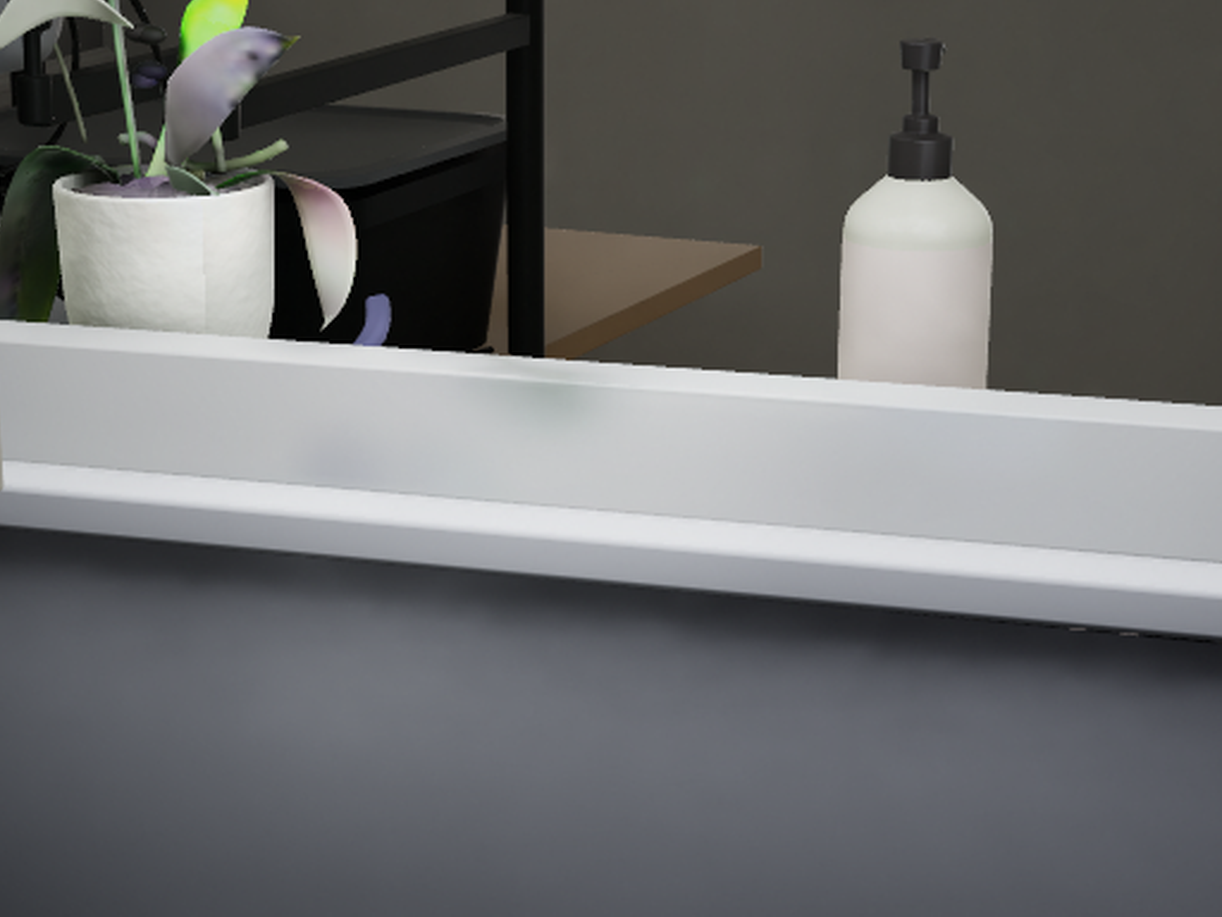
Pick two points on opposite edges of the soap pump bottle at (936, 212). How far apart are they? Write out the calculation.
Real size ≈ 5.7 cm
Edges: (849, 209), (987, 215)
Size in the image = √((987 - 849)² + (215 - 209)²) = 138 px
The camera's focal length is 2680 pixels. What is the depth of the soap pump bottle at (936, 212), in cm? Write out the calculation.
Depth = focal length · real size / size in the image = 2680 · 5.7 / 138 = 110.7 cm
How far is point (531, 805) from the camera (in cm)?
111.0
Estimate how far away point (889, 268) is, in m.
1.100
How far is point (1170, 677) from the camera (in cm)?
102.7
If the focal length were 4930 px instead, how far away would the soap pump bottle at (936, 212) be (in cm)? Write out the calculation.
Depth = focal length · real size / size in the image = 4930 · 5.7 / 138 = 203.6 cm
